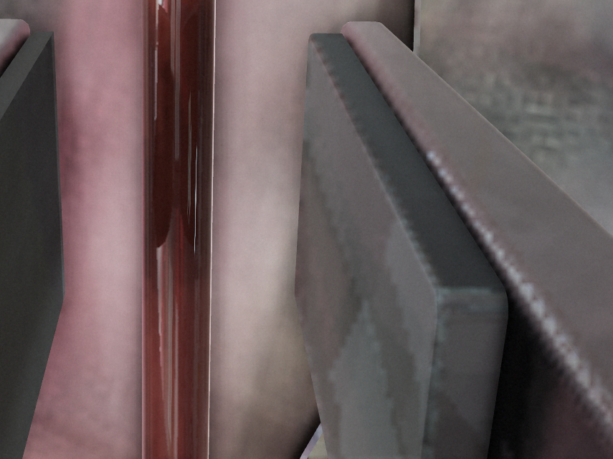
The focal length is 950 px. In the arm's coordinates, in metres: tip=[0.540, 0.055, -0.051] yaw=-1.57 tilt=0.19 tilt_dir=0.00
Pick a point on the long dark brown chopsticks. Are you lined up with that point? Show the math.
Long dark brown chopsticks: at (184, 15)
Going straight down, the gripper lands at: (183, 159)
Error right in the picture ~ 0.000 m
Error up in the picture ~ 0.015 m
Picture right, in the arm's axes = (cos(yaw), sin(yaw)) = (cos(-1.57), sin(-1.57)) = (0.001, -1.000)
Picture up, in the arm's axes = (-sin(yaw), cos(yaw)) = (1.000, 0.001)
Move = error right * picture right + error up * picture up = 0.000 * (0.001, -1.000) + 0.015 * (1.000, 0.001) = (0.015, 0.000) m
New position = tip + move = (0.540, 0.055) + (0.015, 0.000) = (0.555, 0.055) m
Distance to move = sqrt(0.015**2 + 0.000**2) = 0.015 m
Lined up (within 0.02 m)? 0.015 < 0.02, so yes
